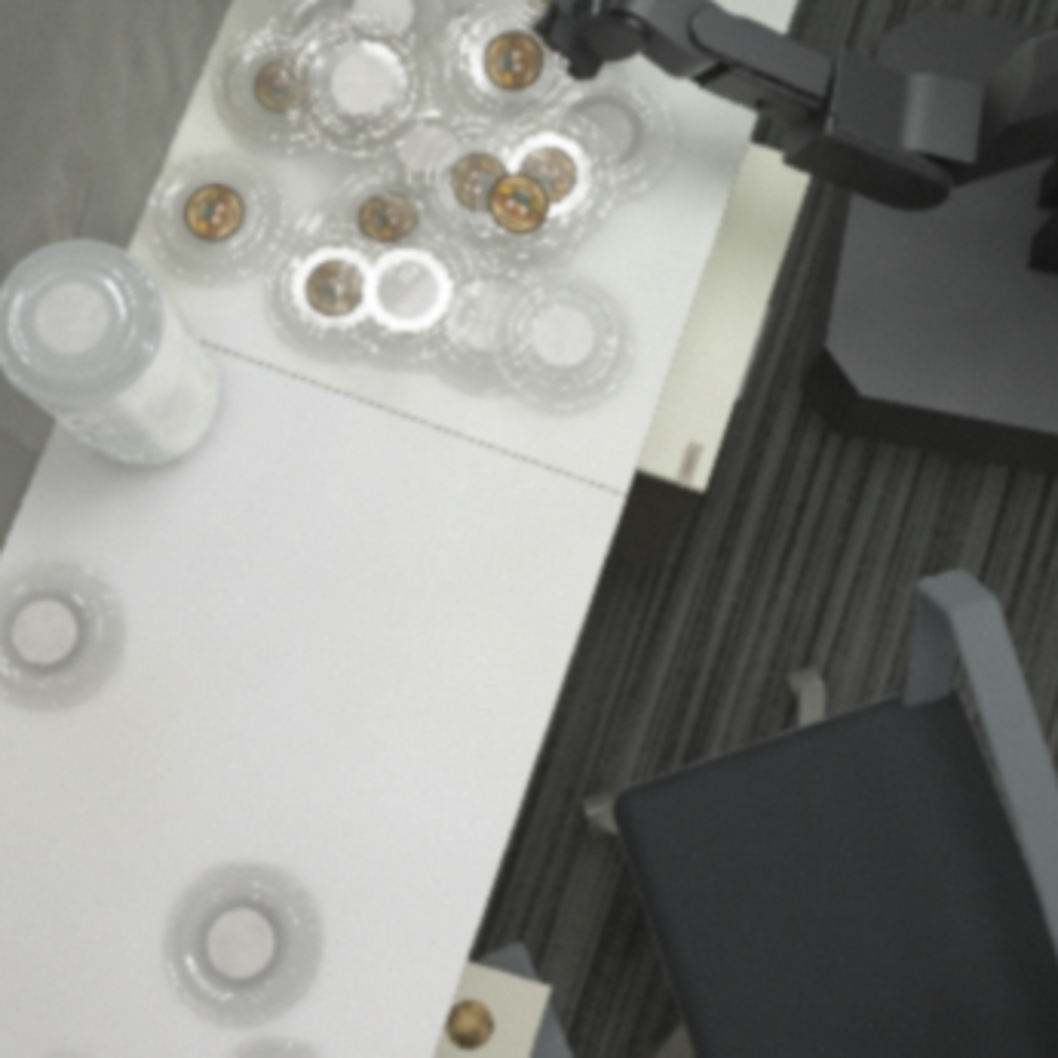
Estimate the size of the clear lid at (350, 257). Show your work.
True size ~ 13.6 cm
Edge pixels: (306, 301), (400, 208)
Size in the image = sqrt((400 - 306)**2 + (301 - 208)**2) = 132 px
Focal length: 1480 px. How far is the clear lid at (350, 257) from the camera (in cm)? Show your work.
Distance = focal length * true size / size in the image = 1480 * 13.6 / 132 = 152.5 cm
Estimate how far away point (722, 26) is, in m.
1.361
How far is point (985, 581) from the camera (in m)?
2.243
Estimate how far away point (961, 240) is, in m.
2.100
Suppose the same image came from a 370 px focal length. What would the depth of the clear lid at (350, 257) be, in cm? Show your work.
Distance = focal length * true size / size in the image = 370 * 13.6 / 132 = 38.1 cm
